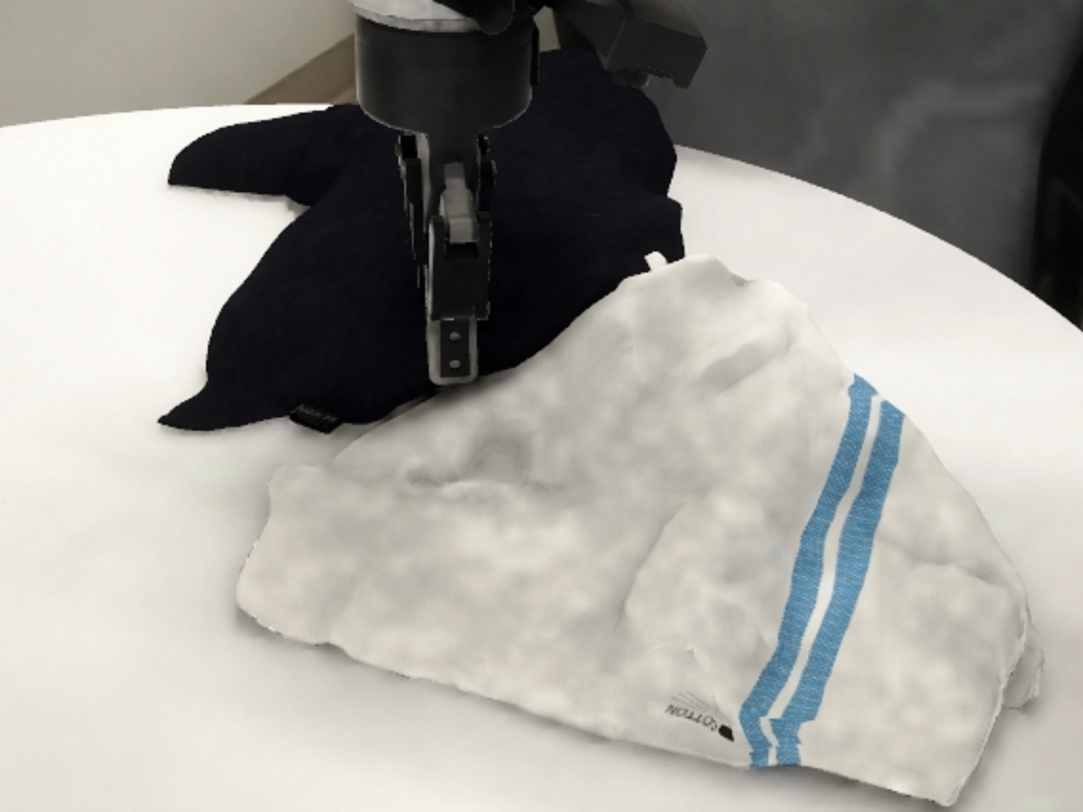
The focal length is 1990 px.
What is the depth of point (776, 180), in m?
1.155
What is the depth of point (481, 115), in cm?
81.3
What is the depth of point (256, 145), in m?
1.143
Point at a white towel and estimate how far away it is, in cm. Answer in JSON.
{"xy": [546, 498], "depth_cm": 84.7}
